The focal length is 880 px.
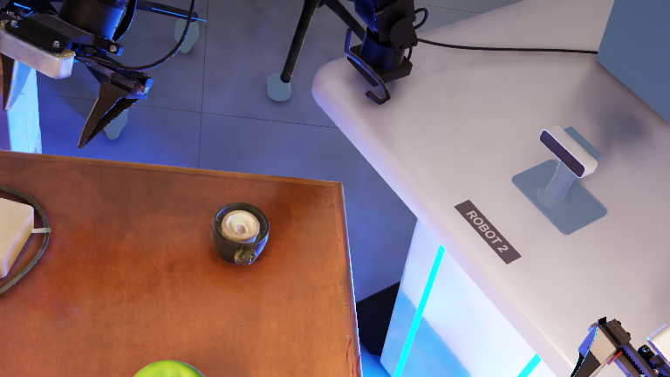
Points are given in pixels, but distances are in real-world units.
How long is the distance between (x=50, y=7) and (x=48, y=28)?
137.1 centimetres

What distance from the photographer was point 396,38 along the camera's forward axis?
3.838 ft

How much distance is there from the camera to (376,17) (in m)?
1.13

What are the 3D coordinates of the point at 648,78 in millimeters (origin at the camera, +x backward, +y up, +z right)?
(-1320, 165, 470)

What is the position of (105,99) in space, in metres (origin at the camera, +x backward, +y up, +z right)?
(-0.877, 0.089, -0.228)

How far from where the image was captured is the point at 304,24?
2.34m

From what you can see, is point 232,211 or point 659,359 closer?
point 659,359

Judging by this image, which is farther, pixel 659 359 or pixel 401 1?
pixel 401 1

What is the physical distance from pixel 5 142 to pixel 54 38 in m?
0.32

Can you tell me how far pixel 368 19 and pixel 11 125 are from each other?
471mm

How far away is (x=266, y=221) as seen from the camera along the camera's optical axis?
966mm

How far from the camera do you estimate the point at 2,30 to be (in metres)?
0.81

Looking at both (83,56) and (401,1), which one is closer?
(83,56)

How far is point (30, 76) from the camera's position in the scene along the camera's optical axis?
112.8 centimetres

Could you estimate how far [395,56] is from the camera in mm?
1218

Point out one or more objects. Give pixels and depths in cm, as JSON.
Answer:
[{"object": "black bottle cap", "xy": [230, 242], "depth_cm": 93.6}, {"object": "cable", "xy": [11, 284], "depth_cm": 88.4}, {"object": "chair", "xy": [276, 88], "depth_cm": 226.3}]

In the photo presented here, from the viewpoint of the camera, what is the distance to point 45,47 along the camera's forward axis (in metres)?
0.80

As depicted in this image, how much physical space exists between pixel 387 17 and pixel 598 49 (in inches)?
16.72
